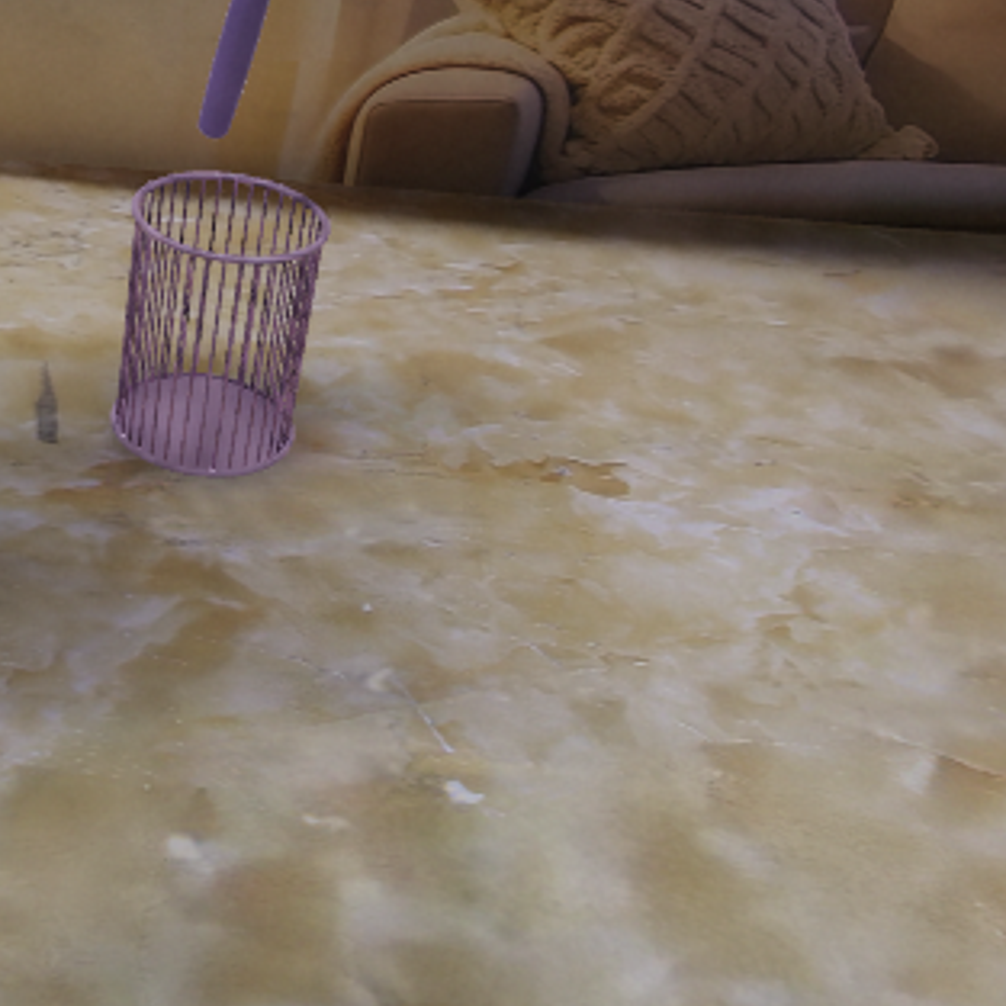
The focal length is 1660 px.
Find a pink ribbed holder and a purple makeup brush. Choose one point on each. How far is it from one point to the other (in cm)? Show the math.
Pink ribbed holder: at (220, 448), depth ≈ 68.1 cm
Purple makeup brush: at (213, 120), depth ≈ 63.9 cm
Difference in the image plane ≈ 13.0 cm
Depth difference = 68.1 - 63.9 = 4.2 cm
Total distance = √(difference in the image plane² + depth difference²) = √(13.0² + 4.2²) = 13.7 cm
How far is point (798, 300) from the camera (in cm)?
89.4
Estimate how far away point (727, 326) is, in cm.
85.4
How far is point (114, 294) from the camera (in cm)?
79.0
